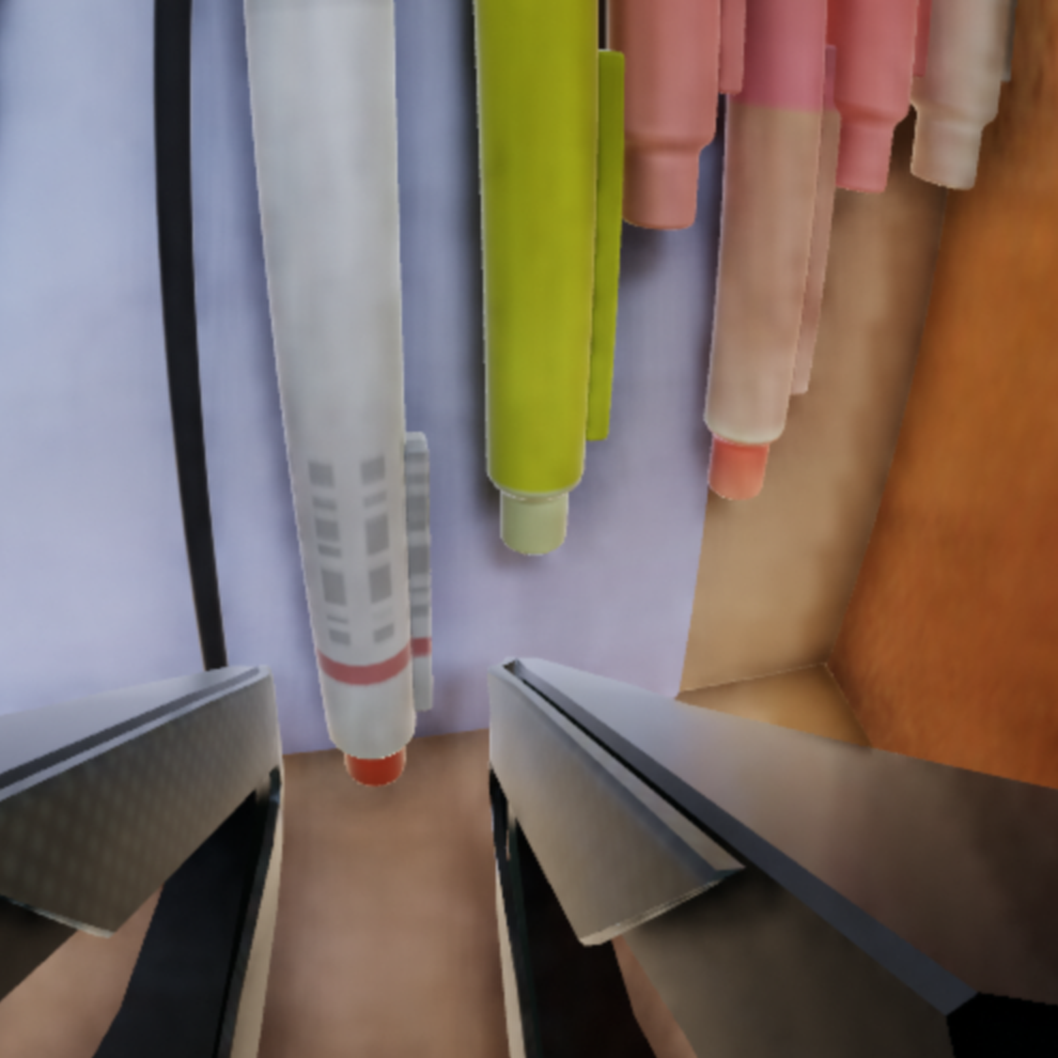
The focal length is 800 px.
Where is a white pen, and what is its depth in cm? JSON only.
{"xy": [377, 565], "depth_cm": 7.5}
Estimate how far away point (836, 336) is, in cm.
7.9
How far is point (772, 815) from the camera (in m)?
0.024
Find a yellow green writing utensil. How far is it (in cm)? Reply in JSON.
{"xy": [539, 146], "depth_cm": 5.3}
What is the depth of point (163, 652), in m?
0.094
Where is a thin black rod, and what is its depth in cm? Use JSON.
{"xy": [204, 580], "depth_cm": 8.3}
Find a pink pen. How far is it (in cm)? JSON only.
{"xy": [774, 210], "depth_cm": 6.0}
